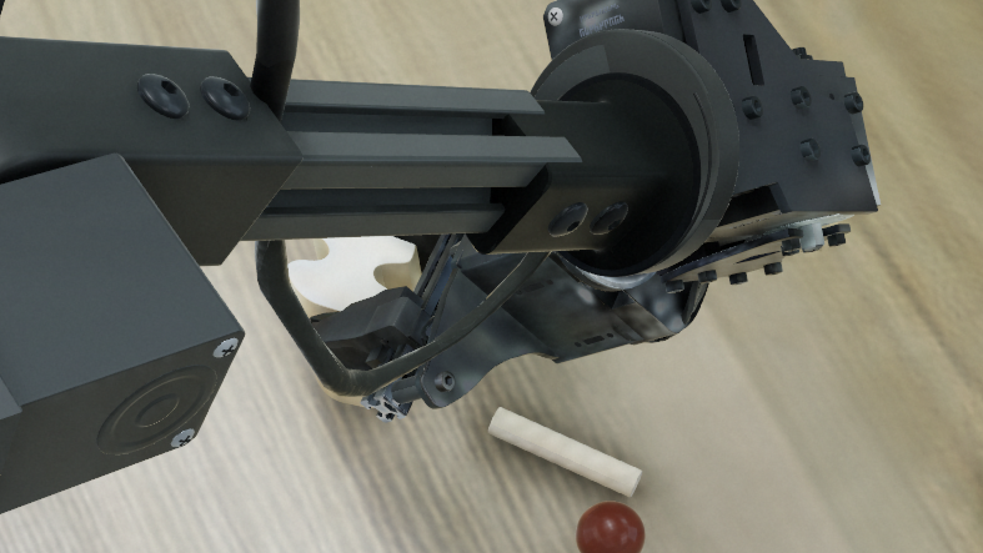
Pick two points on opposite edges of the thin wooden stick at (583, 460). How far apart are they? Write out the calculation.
Actual size ≈ 4.8 cm
Opposite edges: (492, 419), (636, 484)
Size in the image = √((636 - 492)² + (484 - 419)²) = 158 px
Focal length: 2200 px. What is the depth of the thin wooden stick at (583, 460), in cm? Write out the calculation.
Distance from the camera = focal length · actual size / size in the image = 2200 · 4.8 / 158 = 66.8 cm
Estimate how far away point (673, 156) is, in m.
0.442
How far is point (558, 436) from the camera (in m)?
0.661
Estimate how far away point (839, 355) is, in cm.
67.7
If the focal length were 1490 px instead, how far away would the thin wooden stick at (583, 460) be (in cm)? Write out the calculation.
Distance from the camera = focal length · actual size / size in the image = 1490 · 4.8 / 158 = 45.3 cm
